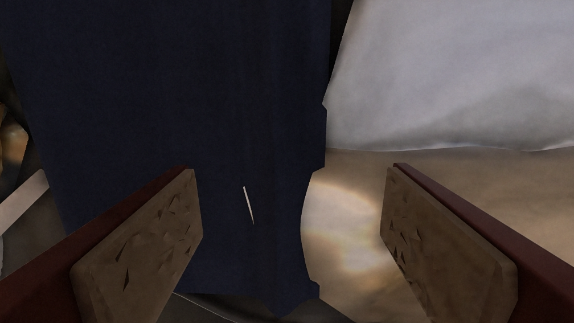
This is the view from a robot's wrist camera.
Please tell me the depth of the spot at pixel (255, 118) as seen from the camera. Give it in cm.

9.6

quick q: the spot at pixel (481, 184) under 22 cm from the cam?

Yep

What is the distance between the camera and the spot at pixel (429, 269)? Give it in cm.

4.7

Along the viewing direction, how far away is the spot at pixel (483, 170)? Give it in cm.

9.9

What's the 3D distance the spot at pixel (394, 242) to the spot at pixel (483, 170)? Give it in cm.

6.5

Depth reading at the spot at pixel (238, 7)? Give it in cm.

8.8

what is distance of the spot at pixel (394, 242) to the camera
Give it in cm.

6.3

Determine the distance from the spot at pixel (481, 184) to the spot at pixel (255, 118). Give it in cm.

9.4

